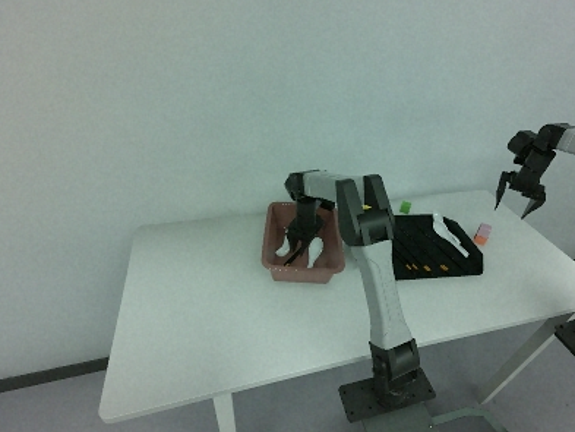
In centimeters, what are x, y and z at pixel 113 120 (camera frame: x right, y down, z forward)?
(-44.9, -24.6, 85.0)

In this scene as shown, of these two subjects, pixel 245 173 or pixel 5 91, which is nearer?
pixel 5 91

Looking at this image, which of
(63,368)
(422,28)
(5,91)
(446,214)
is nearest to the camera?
(5,91)

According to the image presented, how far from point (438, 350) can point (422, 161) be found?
3.210 feet

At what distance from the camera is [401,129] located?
1077mm

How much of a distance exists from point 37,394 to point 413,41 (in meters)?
1.884

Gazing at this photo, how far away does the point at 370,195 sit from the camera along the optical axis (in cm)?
61.4

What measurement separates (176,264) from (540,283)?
1109 millimetres

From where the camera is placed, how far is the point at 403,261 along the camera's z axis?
3.224ft

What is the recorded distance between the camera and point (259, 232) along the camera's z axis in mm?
1071

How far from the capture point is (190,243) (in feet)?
3.317

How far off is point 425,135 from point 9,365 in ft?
6.042

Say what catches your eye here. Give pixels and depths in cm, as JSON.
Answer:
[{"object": "black tray", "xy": [426, 221], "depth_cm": 116.0}]

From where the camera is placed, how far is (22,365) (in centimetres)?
134.6

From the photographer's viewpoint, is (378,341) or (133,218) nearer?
(378,341)

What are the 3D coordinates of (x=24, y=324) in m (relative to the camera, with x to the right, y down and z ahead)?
(-0.961, 0.396, 1.210)

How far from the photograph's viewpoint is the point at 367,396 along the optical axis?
65.0cm

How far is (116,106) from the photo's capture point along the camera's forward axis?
830 mm
